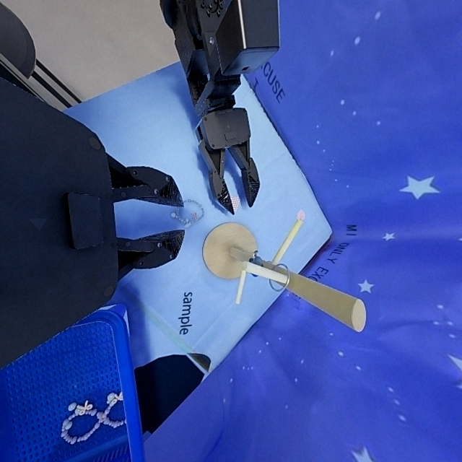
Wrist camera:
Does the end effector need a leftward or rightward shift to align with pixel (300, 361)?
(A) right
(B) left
A
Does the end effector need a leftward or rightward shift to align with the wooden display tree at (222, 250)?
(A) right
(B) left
A
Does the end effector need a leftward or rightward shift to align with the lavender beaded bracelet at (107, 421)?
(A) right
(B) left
B
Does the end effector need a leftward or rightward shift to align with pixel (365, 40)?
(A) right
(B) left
A
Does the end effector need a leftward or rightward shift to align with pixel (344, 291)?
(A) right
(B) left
A
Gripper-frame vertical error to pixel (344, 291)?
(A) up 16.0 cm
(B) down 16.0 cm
B
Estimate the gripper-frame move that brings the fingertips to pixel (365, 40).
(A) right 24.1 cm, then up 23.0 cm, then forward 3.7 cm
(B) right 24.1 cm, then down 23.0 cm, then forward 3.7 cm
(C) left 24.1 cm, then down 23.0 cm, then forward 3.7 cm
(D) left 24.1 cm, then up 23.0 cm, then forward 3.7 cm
A
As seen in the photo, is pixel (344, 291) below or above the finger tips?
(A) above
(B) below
B
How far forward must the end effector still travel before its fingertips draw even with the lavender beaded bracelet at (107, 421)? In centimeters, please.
1.4 cm
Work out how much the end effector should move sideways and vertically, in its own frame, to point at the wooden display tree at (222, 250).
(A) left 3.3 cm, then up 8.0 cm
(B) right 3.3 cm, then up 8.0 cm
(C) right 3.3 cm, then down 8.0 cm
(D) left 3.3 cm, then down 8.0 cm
C
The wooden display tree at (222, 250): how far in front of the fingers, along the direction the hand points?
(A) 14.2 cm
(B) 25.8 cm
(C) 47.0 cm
A
